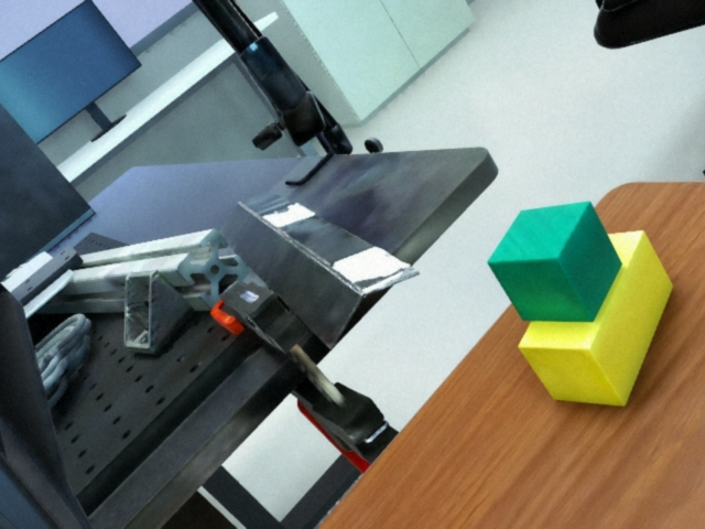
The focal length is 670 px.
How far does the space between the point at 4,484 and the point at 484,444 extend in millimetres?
186

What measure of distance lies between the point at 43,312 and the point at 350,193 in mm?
383

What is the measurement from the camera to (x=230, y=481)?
127.9 centimetres

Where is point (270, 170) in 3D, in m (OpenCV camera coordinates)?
(-0.083, -0.095, 0.673)

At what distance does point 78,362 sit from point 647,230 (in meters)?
0.391

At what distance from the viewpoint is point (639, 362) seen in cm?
24.0

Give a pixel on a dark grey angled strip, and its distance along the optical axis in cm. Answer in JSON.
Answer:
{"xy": [280, 234], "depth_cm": 46.6}

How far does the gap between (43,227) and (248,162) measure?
46.6 centimetres

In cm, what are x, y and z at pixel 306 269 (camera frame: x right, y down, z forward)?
(-2.7, 0.3, 39.8)

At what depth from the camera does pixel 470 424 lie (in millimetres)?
267

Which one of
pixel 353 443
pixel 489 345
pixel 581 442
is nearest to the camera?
pixel 581 442

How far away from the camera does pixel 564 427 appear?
24.0cm

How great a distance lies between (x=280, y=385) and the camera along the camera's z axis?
0.355m

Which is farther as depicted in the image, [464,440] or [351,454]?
[351,454]

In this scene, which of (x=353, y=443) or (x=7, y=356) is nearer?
(x=7, y=356)

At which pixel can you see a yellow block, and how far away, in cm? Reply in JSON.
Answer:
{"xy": [572, 352], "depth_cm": 22.6}

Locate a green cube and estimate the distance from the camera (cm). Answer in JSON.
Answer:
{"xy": [561, 259], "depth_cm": 21.7}

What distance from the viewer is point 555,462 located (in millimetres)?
231

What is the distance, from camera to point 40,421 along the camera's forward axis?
0.457 feet

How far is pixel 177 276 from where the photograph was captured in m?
0.420
